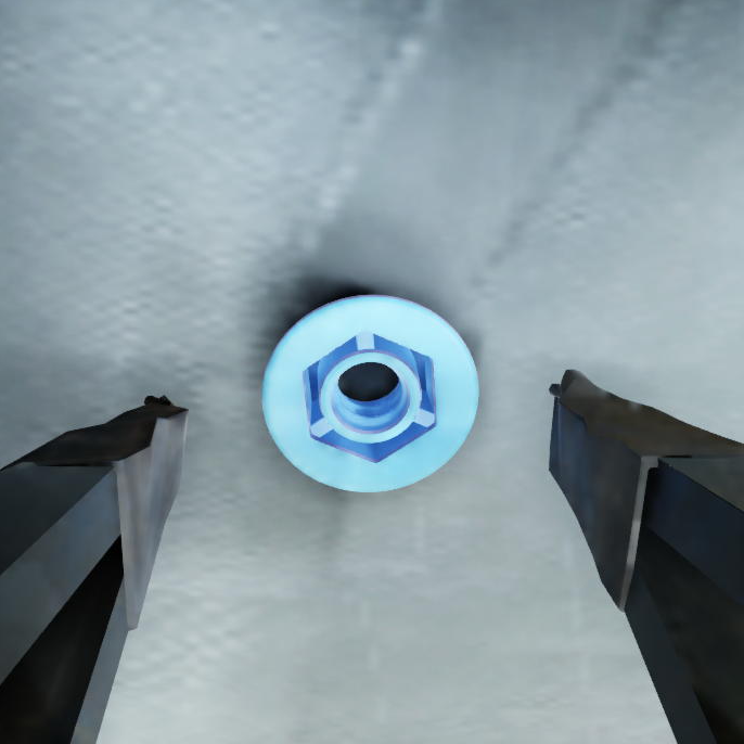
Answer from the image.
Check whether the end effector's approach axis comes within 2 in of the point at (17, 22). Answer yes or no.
No
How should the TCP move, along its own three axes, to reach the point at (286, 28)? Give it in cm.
Go 1.3 cm left, 5.1 cm up and 2.6 cm forward.
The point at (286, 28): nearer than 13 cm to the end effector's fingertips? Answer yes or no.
Yes
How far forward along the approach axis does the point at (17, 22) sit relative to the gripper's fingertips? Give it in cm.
2.5 cm ahead.
